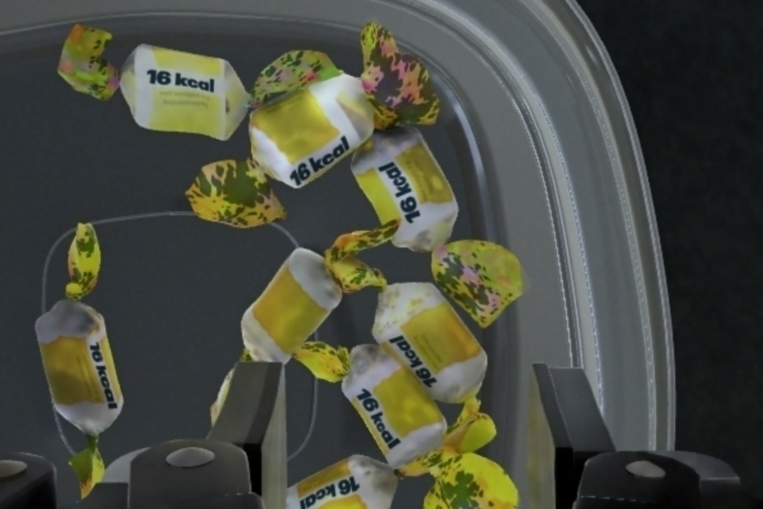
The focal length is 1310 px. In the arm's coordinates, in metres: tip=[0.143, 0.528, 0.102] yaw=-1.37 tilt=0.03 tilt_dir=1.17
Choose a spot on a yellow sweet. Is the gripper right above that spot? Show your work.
Yellow sweet: pixel (88, 353)
Going straight down, the gripper lands at: (410, 310)
Error right in the picture ≈ -0.063 m
Error up in the picture ≈ -0.009 m
Picture right, in the arm's axes = (cos(yaw), sin(yaw)) = (cos(-1.37), sin(-1.37)) = (0.199, -0.980)
Picture up, in the arm's axes = (-sin(yaw), cos(yaw)) = (0.980, 0.199)
Move = error right × picture right + error up × picture up = -0.063 × (0.199, -0.980) + (-0.009) × (0.980, 0.199) = (-0.021, 0.060) m
Target = tip + move = (0.143, 0.528) + (-0.021, 0.060) = (0.122, 0.588) m
Length of the move = √((-0.021)² + 0.060²) = 0.064 m
Lined up (within 0.02 m)? 0.064 ≥ 0.02, so no
